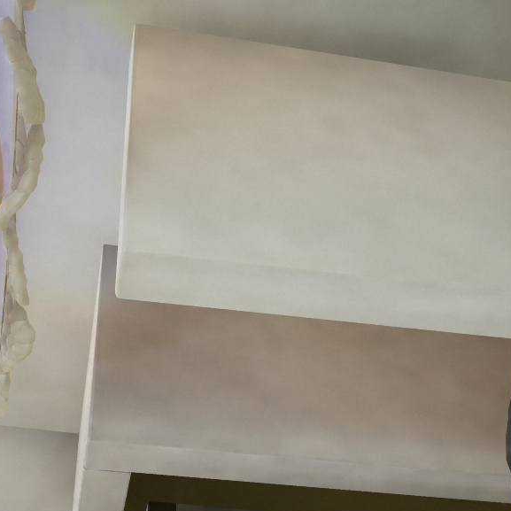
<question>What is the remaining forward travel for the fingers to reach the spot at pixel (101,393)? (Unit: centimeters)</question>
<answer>12.7 centimeters</answer>
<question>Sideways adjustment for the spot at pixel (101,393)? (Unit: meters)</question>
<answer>0.030 meters to the left</answer>
